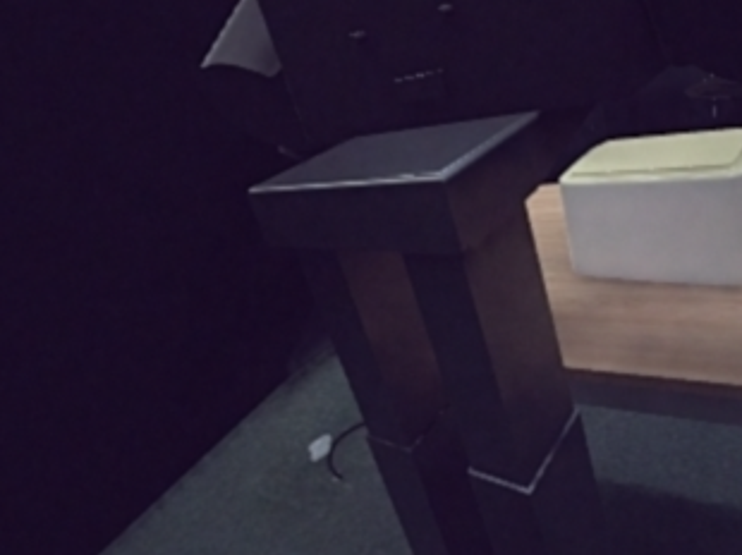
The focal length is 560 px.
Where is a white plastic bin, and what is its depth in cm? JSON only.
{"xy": [714, 216], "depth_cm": 65.8}
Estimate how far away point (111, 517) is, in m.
1.493
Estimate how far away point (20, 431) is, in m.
1.335
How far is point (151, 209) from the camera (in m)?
1.625
